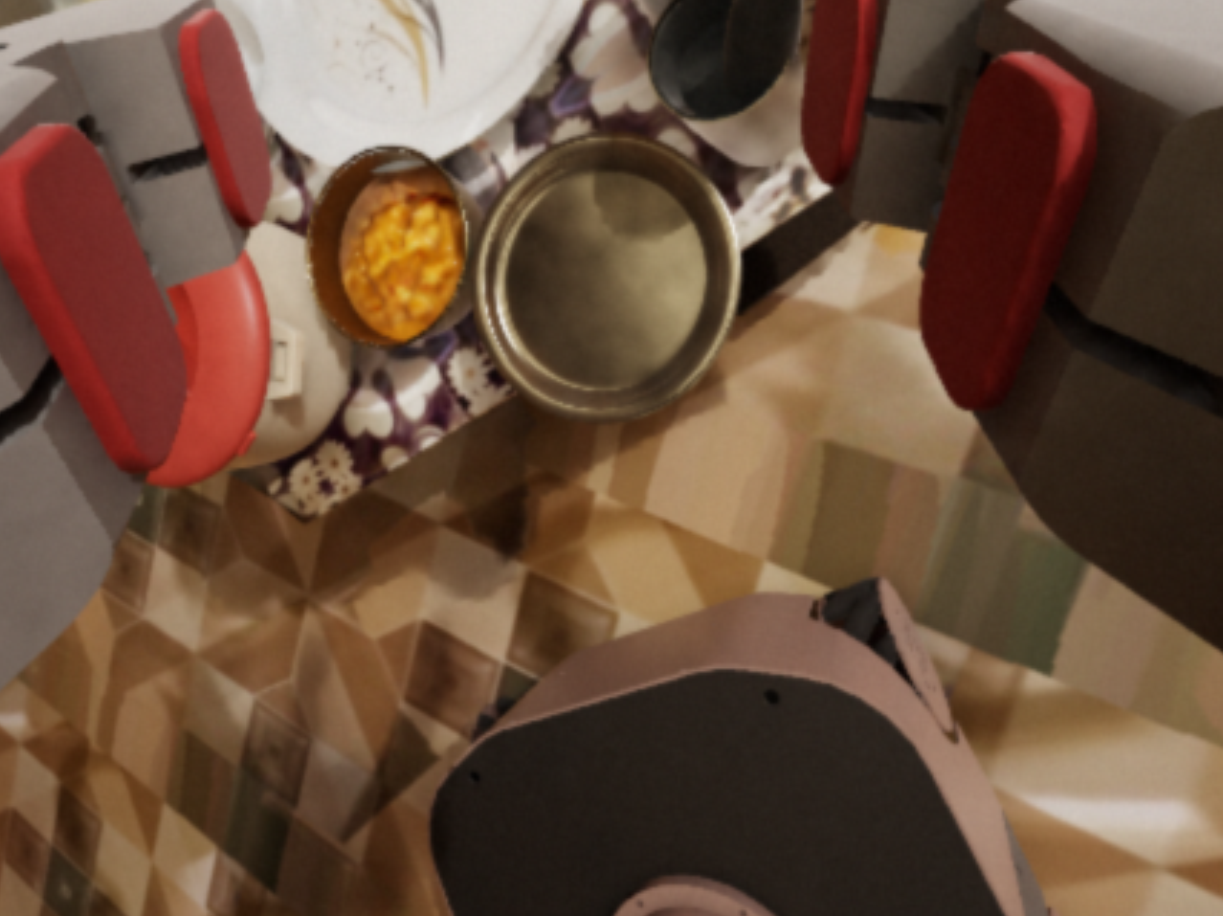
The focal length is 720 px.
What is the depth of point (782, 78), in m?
0.283
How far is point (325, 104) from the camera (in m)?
0.506
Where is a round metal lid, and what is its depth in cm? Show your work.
Position in the image: (584, 334)
Endpoints: (605, 132), (605, 424)
Apparent size = 424 - 132 = 292 px
True size ≈ 15.0 cm
Depth = focal length * true size / apparent size = 720 * 15.0 / 292 = 37.0 cm
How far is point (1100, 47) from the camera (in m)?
0.055
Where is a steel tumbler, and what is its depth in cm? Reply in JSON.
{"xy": [779, 122], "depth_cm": 31.9}
